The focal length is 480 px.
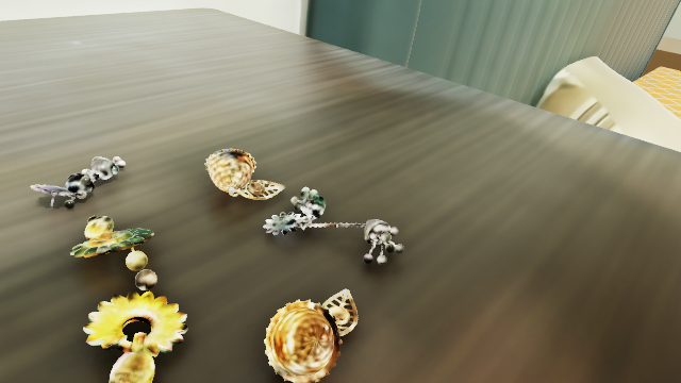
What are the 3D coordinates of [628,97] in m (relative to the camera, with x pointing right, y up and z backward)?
(0.620, 0.203, -1.044)

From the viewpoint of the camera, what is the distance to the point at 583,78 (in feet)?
3.591

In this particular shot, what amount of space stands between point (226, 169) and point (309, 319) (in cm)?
8.5

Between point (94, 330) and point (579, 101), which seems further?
point (579, 101)

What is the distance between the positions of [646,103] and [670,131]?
0.253 feet

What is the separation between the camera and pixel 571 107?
3.316 feet

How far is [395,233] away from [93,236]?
106 mm

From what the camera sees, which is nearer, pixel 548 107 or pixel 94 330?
pixel 94 330

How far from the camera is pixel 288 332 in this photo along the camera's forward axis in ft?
0.434

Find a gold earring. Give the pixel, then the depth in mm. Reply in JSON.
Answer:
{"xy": [299, 334], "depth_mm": 134}

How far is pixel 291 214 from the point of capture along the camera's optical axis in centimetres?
18.7

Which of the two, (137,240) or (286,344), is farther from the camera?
(137,240)

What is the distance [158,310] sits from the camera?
13.5 cm

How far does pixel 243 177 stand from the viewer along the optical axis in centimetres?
19.9

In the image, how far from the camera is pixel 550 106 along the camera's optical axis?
3.406 ft

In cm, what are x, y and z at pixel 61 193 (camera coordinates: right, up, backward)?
(-10.3, -0.1, -17.9)

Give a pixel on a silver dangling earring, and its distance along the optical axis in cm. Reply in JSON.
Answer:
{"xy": [378, 234], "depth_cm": 18.0}

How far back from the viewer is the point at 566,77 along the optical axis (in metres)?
1.097

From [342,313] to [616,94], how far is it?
1.104m
